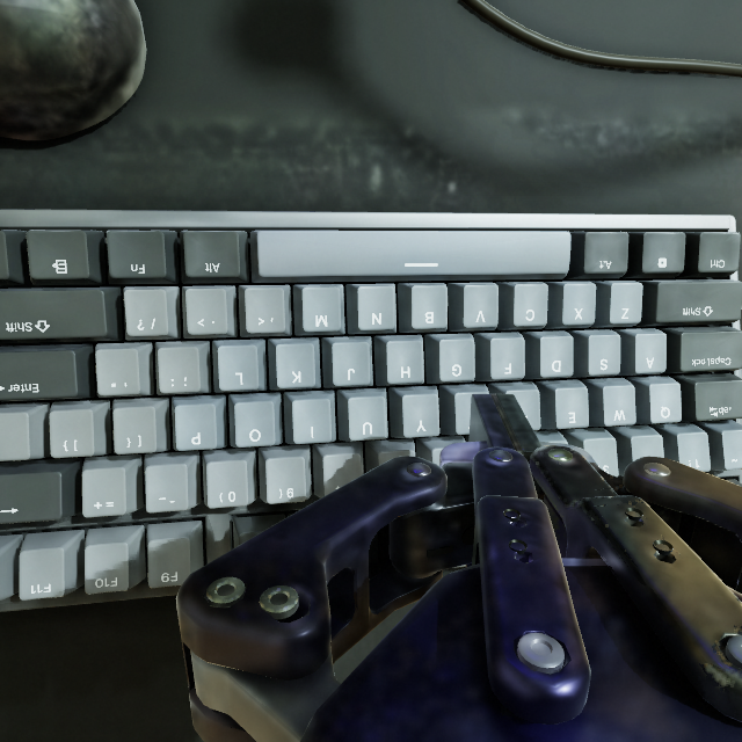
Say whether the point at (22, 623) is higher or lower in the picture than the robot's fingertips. lower
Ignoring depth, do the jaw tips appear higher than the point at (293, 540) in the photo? yes
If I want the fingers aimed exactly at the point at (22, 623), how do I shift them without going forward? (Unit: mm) left by 164; down by 89
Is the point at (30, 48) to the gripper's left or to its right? left
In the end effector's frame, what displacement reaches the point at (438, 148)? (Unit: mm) left by 9; up by 76; forward by 97
